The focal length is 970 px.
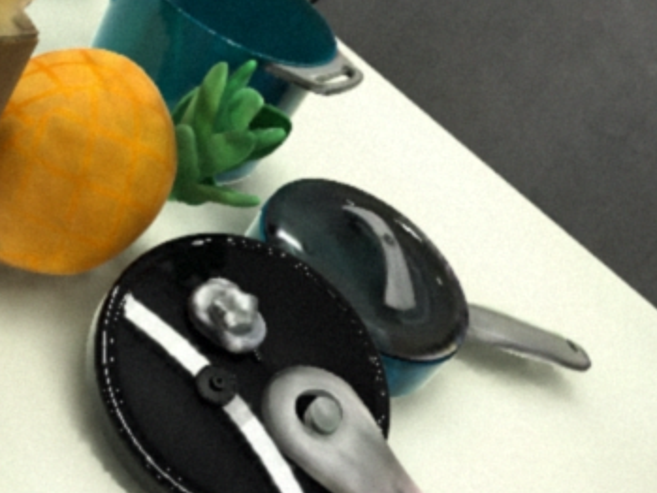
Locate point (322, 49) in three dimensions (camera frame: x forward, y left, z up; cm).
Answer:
(50.9, 0.3, 10.3)

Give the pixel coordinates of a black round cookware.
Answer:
[215,371]

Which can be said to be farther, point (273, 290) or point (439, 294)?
point (439, 294)

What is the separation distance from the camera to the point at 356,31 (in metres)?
1.008

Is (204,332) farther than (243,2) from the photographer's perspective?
No

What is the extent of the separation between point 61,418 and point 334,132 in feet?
1.087

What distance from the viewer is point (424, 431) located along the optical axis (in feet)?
1.470

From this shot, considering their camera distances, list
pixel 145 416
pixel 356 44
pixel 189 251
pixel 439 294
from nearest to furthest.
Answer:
pixel 145 416, pixel 189 251, pixel 439 294, pixel 356 44

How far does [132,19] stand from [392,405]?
215mm

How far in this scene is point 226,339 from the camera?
354mm

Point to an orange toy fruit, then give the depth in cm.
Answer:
[63, 119], 33.5 cm

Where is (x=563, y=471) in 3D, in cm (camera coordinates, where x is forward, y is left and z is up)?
(48.7, -11.5, -11.0)

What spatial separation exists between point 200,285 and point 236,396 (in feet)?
0.145

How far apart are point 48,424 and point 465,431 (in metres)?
0.212

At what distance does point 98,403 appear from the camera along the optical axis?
335 mm

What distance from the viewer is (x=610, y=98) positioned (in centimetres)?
91.4

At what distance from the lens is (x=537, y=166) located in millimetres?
965

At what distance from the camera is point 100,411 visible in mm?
334

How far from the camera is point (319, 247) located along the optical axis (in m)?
0.459
